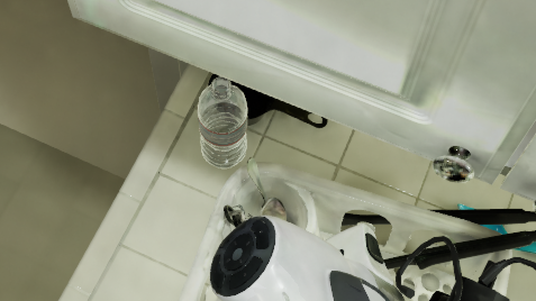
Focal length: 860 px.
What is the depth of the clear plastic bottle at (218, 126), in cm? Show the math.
Real size ≈ 6.1 cm
Edge pixels: (198, 126), (247, 126)
Size in pixels = 247 - 198 = 49 px
Distance from the camera = focal length * real size / size in pixels = 860 * 6.1 / 49 = 107.1 cm
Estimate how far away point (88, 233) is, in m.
2.082
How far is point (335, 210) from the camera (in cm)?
104.7
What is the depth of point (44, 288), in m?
2.019
